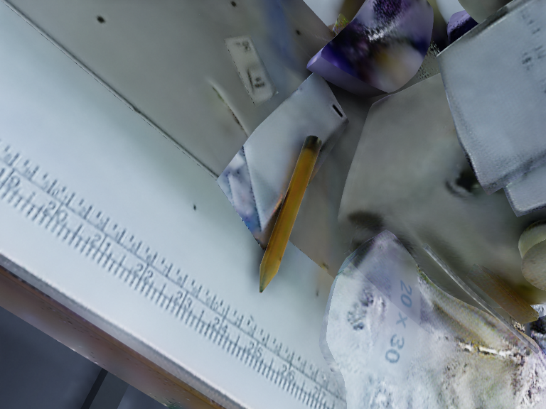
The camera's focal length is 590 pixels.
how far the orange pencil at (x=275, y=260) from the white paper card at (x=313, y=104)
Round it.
0.13 metres

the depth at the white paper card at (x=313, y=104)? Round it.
0.41 metres

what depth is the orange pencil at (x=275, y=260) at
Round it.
0.33 metres

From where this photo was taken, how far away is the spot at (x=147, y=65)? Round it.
0.33 metres

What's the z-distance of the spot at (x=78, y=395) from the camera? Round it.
0.99 metres

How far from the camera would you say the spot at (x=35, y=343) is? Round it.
0.97 metres

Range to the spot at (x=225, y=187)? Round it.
0.34 metres

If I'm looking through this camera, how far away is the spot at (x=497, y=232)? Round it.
0.35 metres

